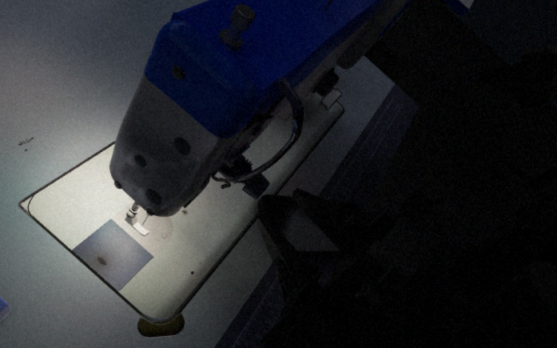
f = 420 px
more distant: the slide plate at (101,253) or the white blue sewing machine at (234,100) = slide plate
foreground pick, the olive-brown curved block at (143,328) vs pixel (328,249) = olive-brown curved block at (143,328)
pixel (439,211) depth value (millimetres) = 2089
estimated depth of pixel (331,118) (millimetres) = 698
